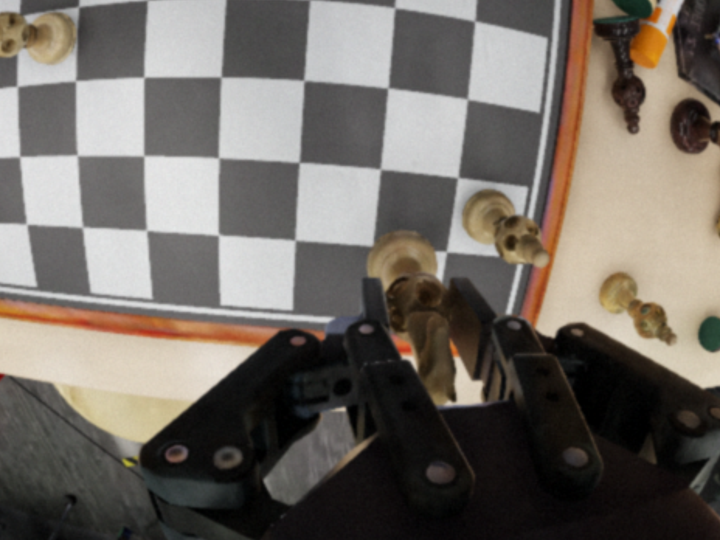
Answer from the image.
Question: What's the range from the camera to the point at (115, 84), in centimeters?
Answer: The depth is 18.9cm.

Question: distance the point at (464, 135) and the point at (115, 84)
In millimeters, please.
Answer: approx 175mm

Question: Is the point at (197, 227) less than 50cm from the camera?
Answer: Yep

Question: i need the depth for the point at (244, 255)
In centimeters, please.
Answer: I'd say 23.0cm.

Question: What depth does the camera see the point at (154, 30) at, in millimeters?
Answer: Roughly 182mm from the viewpoint.

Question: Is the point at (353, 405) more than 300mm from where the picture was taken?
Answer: Nope

